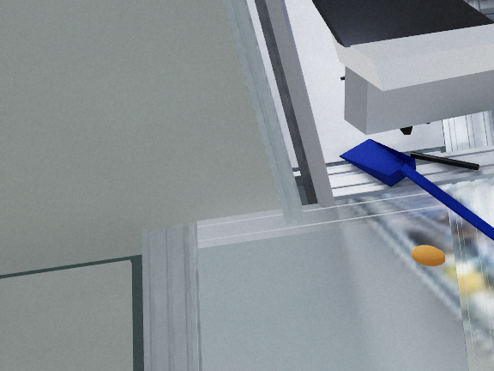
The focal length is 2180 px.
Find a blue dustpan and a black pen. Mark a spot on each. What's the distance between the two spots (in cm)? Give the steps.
Blue dustpan: pixel (376, 161), depth ≈ 365.7 cm
Black pen: pixel (452, 161), depth ≈ 363.2 cm
Difference across the image ≈ 12.6 cm
Depth difference = 365.7 - 363.2 = 2.5 cm
Straight-line distance = sqrt(difference across the image^2 + depth difference^2) = sqrt(12.6^2 + 2.5^2) = 12.8 cm
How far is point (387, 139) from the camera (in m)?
3.692
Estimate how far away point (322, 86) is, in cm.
378.5
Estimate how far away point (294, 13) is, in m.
3.898
